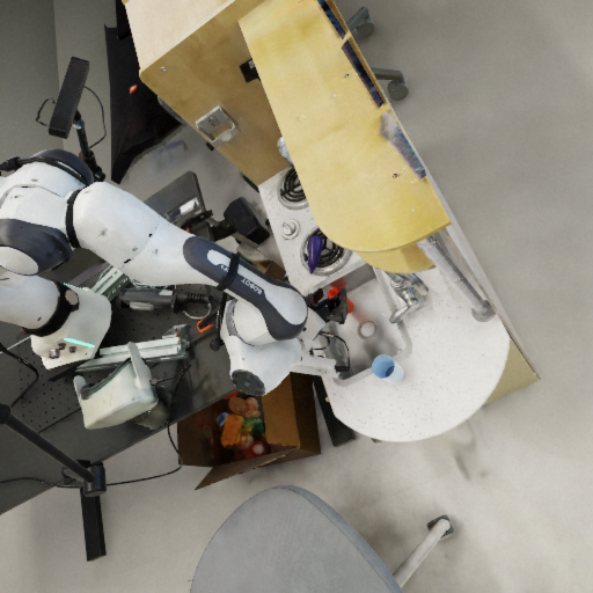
the chair at (402, 92) camera distance: 6.9 ft
the faucet handle at (410, 301) camera distance: 3.9 ft
point (459, 94) camera distance: 6.6 ft
